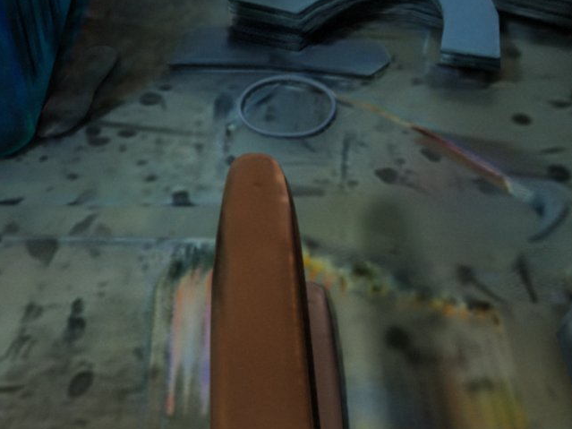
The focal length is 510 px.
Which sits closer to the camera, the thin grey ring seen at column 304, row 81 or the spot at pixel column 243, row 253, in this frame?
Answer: Closer: the spot at pixel column 243, row 253
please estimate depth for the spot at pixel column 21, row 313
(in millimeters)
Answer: The depth is 189mm.
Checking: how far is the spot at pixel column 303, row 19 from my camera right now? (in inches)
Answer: 11.0in.
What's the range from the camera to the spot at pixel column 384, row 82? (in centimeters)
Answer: Roughly 28.1cm.
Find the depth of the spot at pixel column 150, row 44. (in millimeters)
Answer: 304mm.
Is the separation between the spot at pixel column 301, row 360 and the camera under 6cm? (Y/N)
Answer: N
